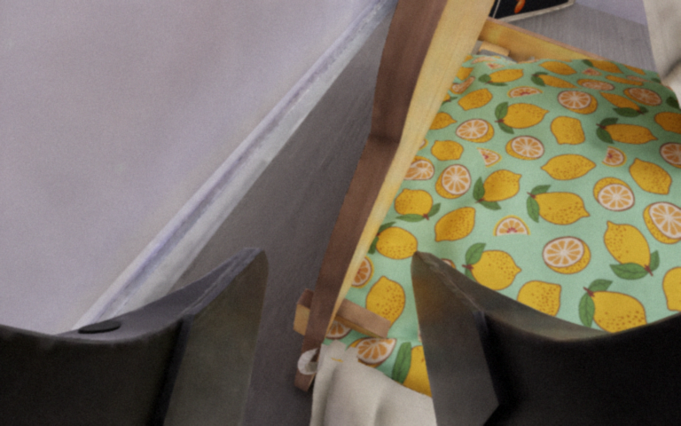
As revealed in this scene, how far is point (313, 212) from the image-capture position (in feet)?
1.136

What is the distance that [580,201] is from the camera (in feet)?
0.644

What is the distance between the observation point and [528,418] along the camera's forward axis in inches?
2.58

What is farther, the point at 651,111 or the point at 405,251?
the point at 651,111

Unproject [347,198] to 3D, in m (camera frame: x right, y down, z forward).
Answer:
(0.002, -0.005, 0.126)

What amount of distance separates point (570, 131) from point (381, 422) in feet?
0.600

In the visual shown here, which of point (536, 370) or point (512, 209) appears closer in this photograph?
point (536, 370)

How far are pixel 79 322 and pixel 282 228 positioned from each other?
6.14 inches

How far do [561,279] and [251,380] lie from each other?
19.1cm

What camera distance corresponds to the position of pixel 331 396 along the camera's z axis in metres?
0.170

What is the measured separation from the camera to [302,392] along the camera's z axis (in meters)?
0.255

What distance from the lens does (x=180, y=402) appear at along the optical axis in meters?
0.075

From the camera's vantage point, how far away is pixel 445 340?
4.15 inches

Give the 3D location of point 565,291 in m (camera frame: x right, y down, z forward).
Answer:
(0.100, 0.035, 0.177)

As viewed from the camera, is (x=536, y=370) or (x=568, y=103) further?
(x=568, y=103)

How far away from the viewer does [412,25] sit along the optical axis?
83 millimetres

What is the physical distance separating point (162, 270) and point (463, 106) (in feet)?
0.817
